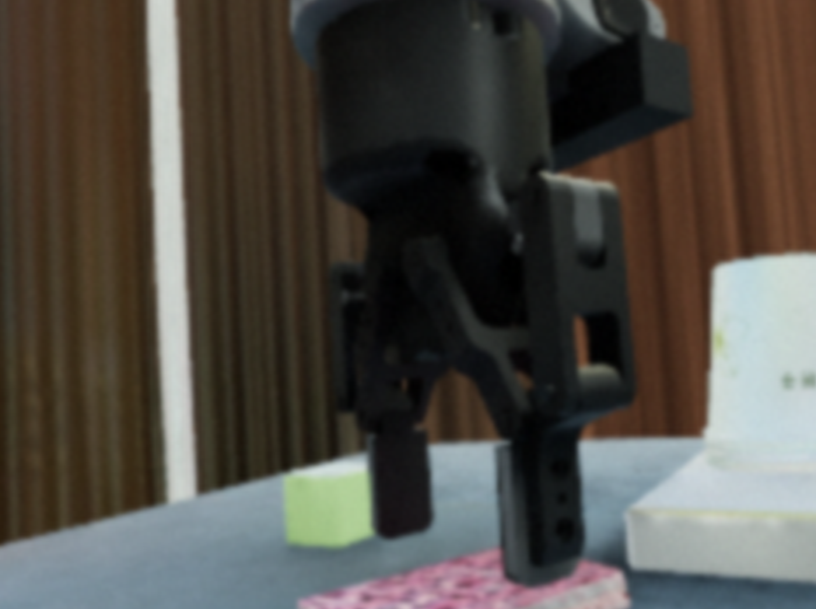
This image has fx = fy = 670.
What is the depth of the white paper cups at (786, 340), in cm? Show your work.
Actual size ~ 9.0 cm
Edges: (786, 256), (786, 444)
Size in pixels = 444 - 256 = 188 px
Depth = focal length * actual size / size in pixels = 670 * 9.0 / 188 = 32.1 cm
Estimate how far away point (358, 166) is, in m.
0.193
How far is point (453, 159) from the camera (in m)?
0.194
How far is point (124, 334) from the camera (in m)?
0.808
